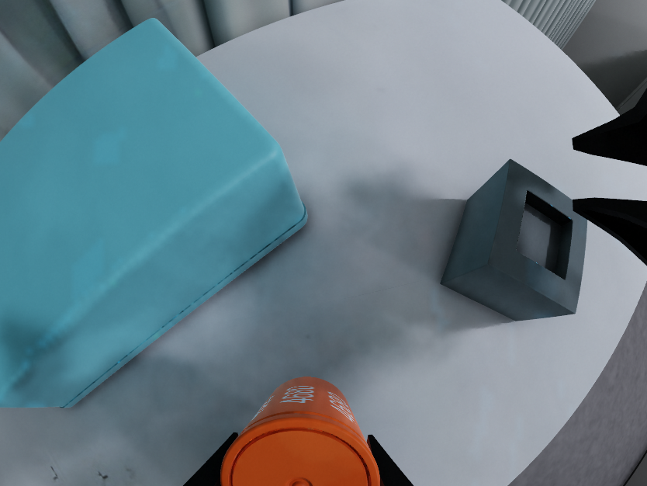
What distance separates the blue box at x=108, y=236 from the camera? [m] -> 0.140
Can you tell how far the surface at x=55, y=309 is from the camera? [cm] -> 12.6
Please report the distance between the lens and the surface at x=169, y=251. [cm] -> 15.3
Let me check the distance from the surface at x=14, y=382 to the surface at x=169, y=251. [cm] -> 16.2
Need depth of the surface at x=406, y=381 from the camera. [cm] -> 22.4
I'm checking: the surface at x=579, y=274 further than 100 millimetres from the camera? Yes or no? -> yes
